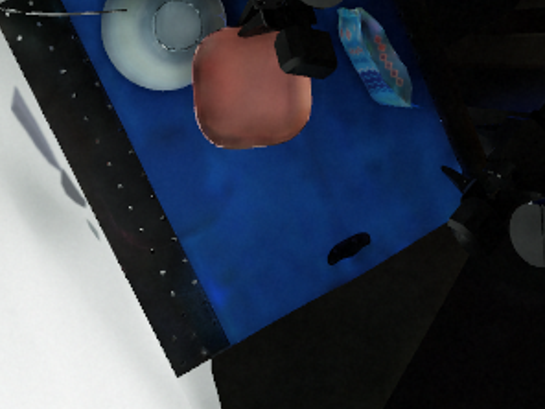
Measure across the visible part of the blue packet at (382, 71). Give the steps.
Actual size ≈ 13.7 cm
Edge pixels: (346, 9), (403, 106)
Apparent size = √((403 - 346)² + (106 - 9)²) = 113 px
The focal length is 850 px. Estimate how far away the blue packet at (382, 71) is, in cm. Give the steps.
Distance from the camera = focal length · actual size / apparent size = 850 · 13.7 / 113 = 103.1 cm
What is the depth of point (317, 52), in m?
0.815
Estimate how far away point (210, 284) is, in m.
1.045
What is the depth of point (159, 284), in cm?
102.8
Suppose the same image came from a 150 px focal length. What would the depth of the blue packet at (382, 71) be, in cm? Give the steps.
Distance from the camera = focal length · actual size / apparent size = 150 · 13.7 / 113 = 18.2 cm
